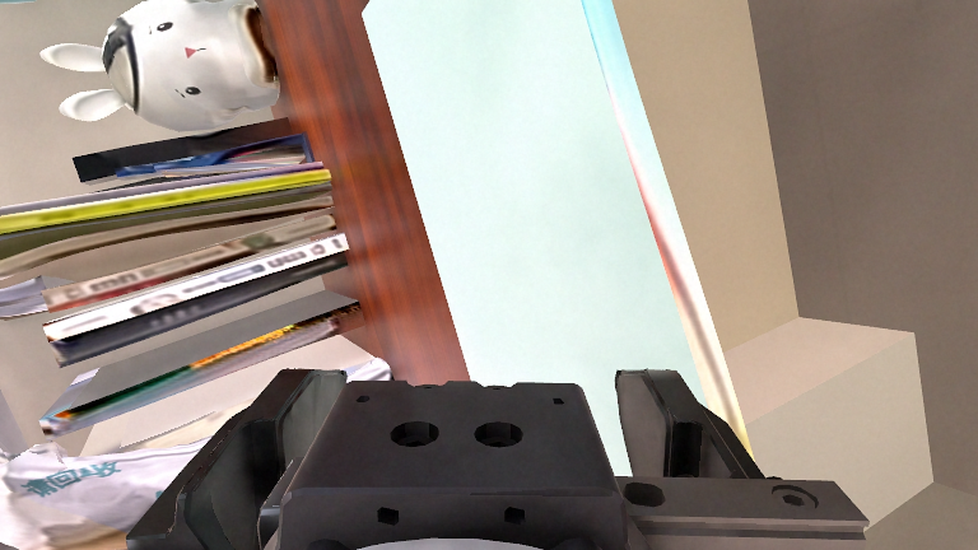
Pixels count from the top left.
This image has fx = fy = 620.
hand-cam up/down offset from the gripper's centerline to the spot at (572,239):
1.2 in up.
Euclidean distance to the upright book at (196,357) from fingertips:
17.4 in.
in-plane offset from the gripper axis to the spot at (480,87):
0.0 in left; 3.2 in up.
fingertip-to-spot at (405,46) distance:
6.7 in.
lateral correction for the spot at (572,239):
Right.
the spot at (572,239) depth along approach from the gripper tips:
1.7 in.
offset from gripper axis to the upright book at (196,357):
9.8 in left; 4.9 in down.
